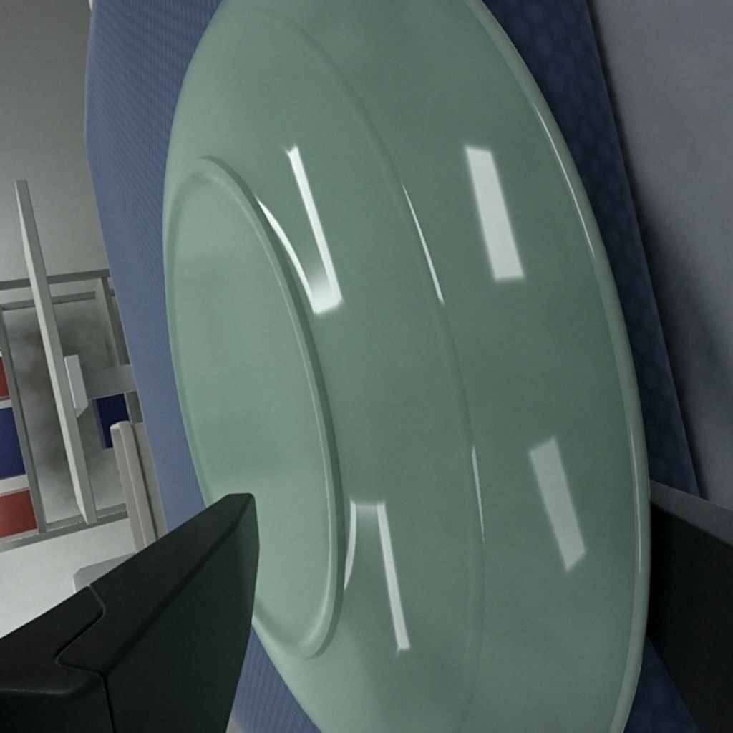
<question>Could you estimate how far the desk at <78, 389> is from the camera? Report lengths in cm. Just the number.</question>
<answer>157.0</answer>
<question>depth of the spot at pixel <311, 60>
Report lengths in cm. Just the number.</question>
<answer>10.6</answer>
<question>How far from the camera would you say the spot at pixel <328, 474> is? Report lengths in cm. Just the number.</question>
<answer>11.1</answer>
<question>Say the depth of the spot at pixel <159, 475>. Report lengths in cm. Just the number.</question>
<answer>45.7</answer>
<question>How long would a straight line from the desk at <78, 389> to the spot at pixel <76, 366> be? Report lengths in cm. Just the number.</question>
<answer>5.5</answer>
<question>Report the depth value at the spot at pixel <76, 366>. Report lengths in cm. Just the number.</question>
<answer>157.4</answer>
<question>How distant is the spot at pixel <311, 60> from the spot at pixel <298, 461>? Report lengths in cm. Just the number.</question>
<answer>6.9</answer>
